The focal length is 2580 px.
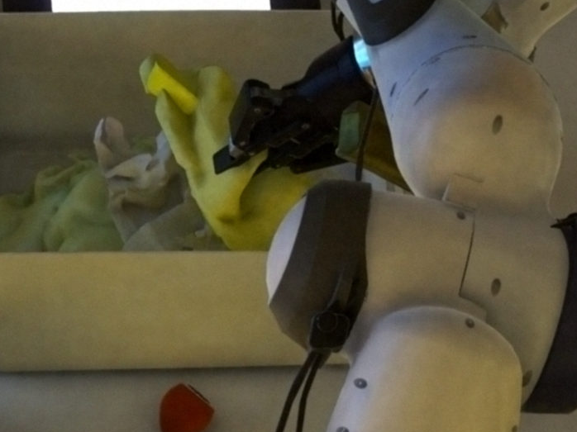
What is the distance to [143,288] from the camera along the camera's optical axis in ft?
6.978

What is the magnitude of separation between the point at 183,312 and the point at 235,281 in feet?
0.190

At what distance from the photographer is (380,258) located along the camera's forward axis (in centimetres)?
152.0

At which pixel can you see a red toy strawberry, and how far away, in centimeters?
(191, 410), 213.3 centimeters

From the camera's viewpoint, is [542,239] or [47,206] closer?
[542,239]

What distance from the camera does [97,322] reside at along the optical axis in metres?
2.158

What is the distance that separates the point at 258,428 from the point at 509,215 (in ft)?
2.138

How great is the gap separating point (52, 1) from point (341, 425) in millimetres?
1080

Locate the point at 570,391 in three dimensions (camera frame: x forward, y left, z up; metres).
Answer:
(1.546, -0.169, -0.105)

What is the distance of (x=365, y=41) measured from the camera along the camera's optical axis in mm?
1738

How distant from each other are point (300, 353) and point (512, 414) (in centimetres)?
74.7

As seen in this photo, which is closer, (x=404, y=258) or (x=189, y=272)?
(x=404, y=258)

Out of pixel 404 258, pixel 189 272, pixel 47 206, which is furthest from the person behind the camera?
pixel 47 206

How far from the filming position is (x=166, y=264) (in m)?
2.105

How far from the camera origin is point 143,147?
7.527 feet

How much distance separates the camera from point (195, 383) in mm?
2206

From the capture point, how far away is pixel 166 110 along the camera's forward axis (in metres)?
2.168

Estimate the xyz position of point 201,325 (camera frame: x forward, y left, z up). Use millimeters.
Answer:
(2167, 73, -92)
